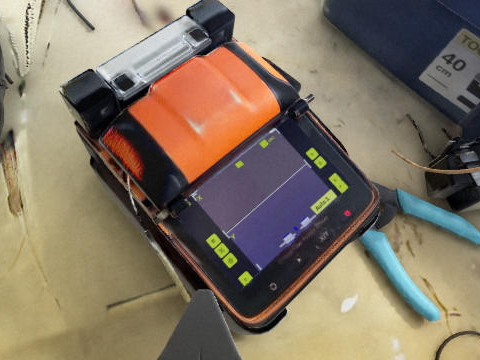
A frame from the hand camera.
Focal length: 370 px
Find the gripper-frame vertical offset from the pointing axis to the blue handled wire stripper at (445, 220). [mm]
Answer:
down: 92 mm
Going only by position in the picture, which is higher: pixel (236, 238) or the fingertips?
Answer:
pixel (236, 238)
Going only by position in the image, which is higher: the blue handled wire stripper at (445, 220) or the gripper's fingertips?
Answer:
the blue handled wire stripper at (445, 220)
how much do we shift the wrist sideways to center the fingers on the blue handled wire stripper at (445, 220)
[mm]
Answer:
right: 201 mm
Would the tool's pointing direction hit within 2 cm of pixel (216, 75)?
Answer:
no
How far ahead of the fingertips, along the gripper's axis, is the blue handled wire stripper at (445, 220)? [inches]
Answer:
7.5 in
